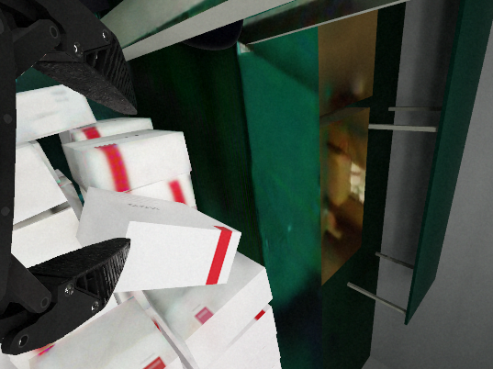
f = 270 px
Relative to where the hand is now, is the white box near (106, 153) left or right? Left.
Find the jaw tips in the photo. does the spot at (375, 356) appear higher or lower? Lower.
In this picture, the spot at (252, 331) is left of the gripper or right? Right.
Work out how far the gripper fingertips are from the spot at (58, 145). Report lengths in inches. 16 inches.
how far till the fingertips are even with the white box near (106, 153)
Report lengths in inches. 4 inches.
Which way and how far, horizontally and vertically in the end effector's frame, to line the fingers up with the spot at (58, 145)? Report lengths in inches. Left 11 inches, up 3 inches.
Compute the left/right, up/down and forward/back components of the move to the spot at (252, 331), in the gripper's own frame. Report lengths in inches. Right 3 inches, down 8 inches, forward 7 inches.
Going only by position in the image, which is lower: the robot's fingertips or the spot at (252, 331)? The spot at (252, 331).
